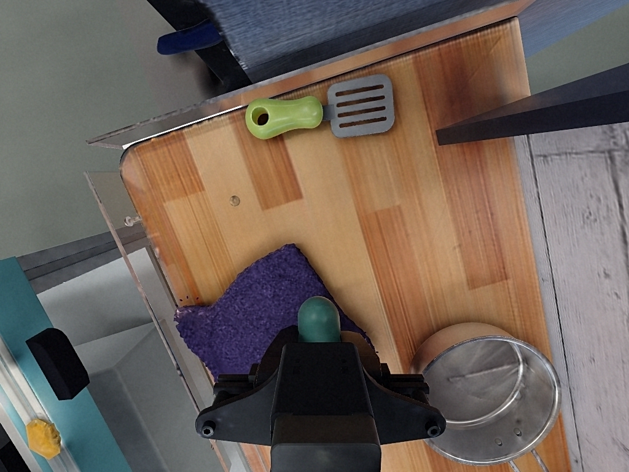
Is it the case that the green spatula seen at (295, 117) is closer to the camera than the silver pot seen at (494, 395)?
Yes.
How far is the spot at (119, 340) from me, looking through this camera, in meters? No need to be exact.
Roughly 0.53 meters from the viewpoint.
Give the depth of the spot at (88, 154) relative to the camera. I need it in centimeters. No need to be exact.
The spot at (88, 154) sits about 70 centimeters away.
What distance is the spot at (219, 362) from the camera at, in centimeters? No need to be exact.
Around 21 centimeters.
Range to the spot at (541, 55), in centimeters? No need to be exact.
It's about 66 centimeters away.
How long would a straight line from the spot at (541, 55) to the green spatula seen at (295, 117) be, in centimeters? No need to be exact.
roughly 77 centimeters
